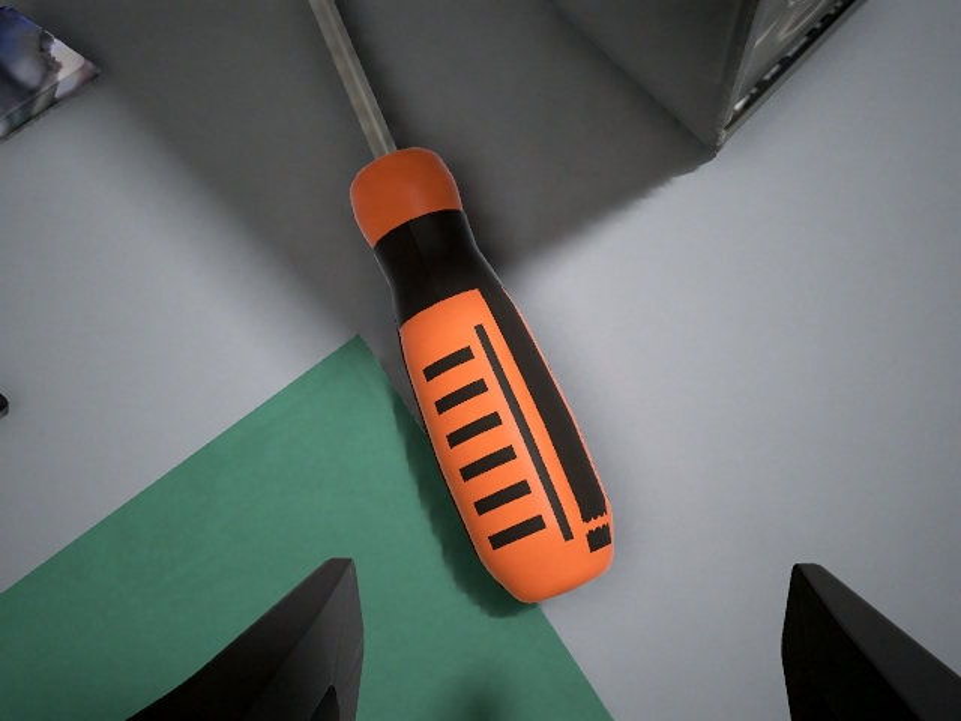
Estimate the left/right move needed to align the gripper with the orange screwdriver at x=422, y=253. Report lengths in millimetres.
My estimate is 30 millimetres left.
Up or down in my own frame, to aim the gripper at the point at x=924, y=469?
It's down in the gripper's frame.
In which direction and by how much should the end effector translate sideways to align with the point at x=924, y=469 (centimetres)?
Estimate: 8.1 centimetres right.
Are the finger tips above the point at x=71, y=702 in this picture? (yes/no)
Yes.
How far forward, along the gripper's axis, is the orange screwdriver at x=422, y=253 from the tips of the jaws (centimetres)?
About 10.6 centimetres.
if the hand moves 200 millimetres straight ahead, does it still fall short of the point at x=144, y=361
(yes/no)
no
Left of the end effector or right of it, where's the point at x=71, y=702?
My answer: left.
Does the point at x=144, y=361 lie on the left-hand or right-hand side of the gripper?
Left for the point at x=144, y=361.
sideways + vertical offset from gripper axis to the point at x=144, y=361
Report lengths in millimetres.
Move 103 millimetres left and 38 millimetres down.
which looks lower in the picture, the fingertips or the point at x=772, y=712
In the picture, the point at x=772, y=712 appears lower than the fingertips.
